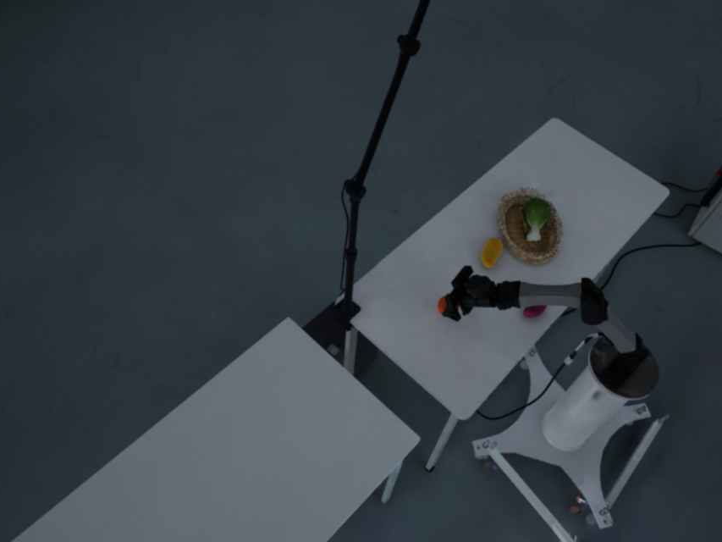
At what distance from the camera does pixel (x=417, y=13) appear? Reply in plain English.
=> Roughly 1.55 m.
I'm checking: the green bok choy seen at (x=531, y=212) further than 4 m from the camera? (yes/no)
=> no
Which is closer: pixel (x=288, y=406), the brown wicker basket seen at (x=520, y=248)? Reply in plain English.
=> I'd say pixel (x=288, y=406).
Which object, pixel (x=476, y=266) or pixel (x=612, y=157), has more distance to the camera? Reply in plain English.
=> That would be pixel (x=612, y=157).
